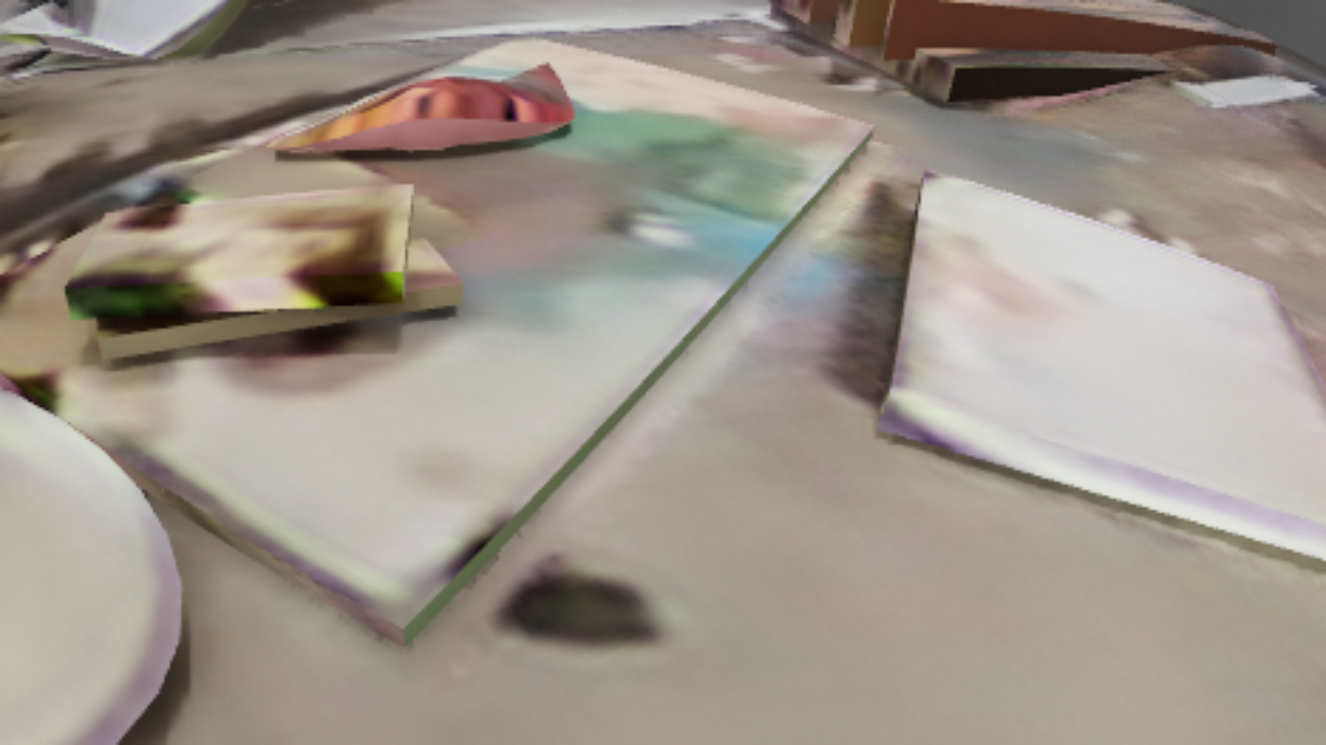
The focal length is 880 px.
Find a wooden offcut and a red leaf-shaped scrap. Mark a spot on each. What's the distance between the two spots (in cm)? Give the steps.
Wooden offcut: pixel (273, 262), depth ~ 26.7 cm
Red leaf-shaped scrap: pixel (517, 114), depth ~ 41.8 cm
Offset across the image ~ 11.2 cm
Depth offset = 41.8 - 26.7 = 15.1 cm
Total distance = sqrt(offset across the image**2 + depth offset**2) = sqrt(11.2**2 + 15.1**2) = 18.8 cm
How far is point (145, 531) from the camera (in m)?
0.201
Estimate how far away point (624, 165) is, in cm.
42.4
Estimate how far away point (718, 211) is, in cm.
39.1
